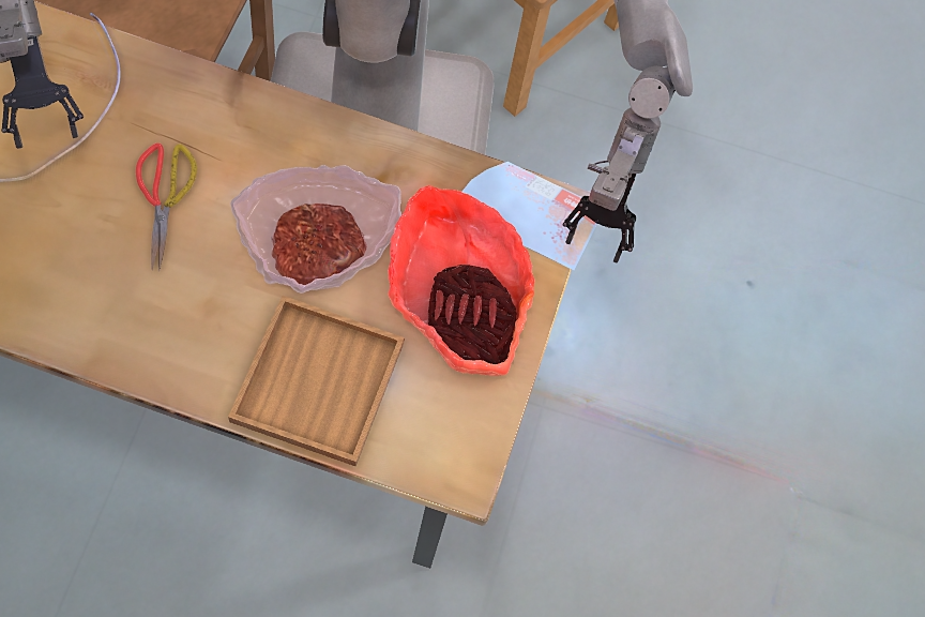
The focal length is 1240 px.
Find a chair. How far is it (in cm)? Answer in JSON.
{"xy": [533, 51], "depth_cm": 277.1}
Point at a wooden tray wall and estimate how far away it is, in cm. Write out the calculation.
Pixel: (395, 337)
Edge pixels: (280, 299), (403, 342)
Size in pixels = sqrt((403 - 280)**2 + (342 - 299)**2) = 130 px
Real size ~ 20.1 cm
Depth = focal length * real size / size in pixels = 1240 * 20.1 / 130 = 191.7 cm
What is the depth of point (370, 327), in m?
1.907
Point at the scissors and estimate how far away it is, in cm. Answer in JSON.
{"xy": [158, 235], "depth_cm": 195.0}
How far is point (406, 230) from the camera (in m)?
1.963
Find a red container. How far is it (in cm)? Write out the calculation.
Pixel: (440, 230)
Edge pixels: (390, 258), (530, 305)
Size in pixels = sqrt((530 - 390)**2 + (305 - 258)**2) = 148 px
Real size ~ 22.9 cm
Depth = focal length * real size / size in pixels = 1240 * 22.9 / 148 = 191.9 cm
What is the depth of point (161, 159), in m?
2.000
